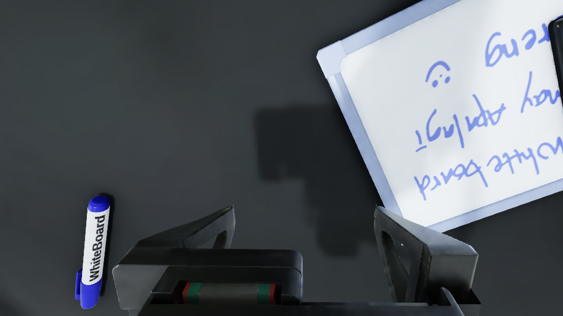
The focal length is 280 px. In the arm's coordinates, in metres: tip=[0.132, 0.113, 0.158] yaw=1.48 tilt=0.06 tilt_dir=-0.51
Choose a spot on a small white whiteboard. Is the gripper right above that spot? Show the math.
Small white whiteboard: pixel (450, 98)
Going straight down, the gripper lands at: (305, 167)
Gap right in the picture ~ 0.114 m
Gap up in the picture ~ 0.068 m
Picture right, in the arm's axes = (cos(yaw), sin(yaw)) = (cos(1.48), sin(1.48)) = (0.091, 0.996)
Picture up, in the arm's axes = (-sin(yaw), cos(yaw)) = (-0.996, 0.091)
Move = gap right * picture right + gap up * picture up = 0.114 * (0.091, 0.996) + 0.068 * (-0.996, 0.091) = (-0.057, 0.120) m
New position = tip + move = (0.132, 0.113) + (-0.057, 0.120) = (0.075, 0.233) m
Distance to move = sqrt((-0.057)**2 + 0.120**2) = 0.133 m
Lined up (within 0.02 m)? 0.133 >= 0.02, so no
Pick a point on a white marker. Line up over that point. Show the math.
White marker: pixel (90, 277)
Going straight down, the gripper lands at: (305, 167)
Gap right in the picture ~ -0.213 m
Gap up in the picture ~ -0.114 m
Picture right, in the arm's axes = (cos(yaw), sin(yaw)) = (cos(1.48), sin(1.48)) = (0.091, 0.996)
Picture up, in the arm's axes = (-sin(yaw), cos(yaw)) = (-0.996, 0.091)
Move = gap right * picture right + gap up * picture up = -0.213 * (0.091, 0.996) + (-0.114) * (-0.996, 0.091) = (0.094, -0.223) m
New position = tip + move = (0.132, 0.113) + (0.094, -0.223) = (0.226, -0.110) m
Distance to move = sqrt(0.094**2 + (-0.223)**2) = 0.242 m
Lined up already (within 0.02 m)? 0.242 >= 0.02, so no
